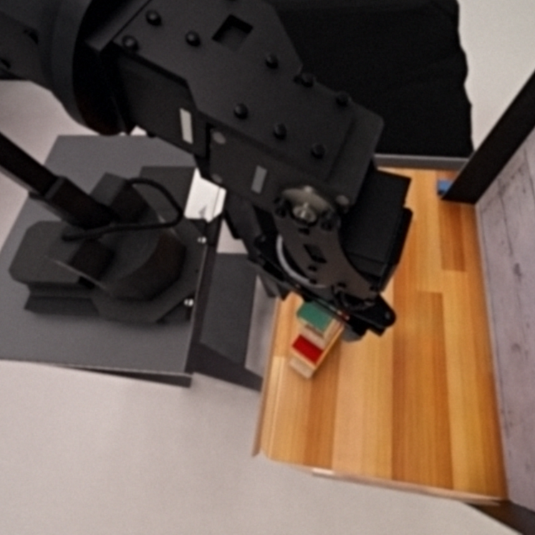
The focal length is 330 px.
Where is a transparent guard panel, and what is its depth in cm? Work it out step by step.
Pixel: (447, 497)
Opposite edges: (312, 474), (490, 504)
Size in the image = √((490 − 312)² + (504 − 474)²) = 181 px
Physical size ≈ 16.6 cm
Depth = focal length × physical size / size in the image = 330 × 16.6 / 181 = 30.3 cm
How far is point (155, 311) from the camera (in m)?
0.387
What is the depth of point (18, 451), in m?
1.021
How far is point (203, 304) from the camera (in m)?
0.429
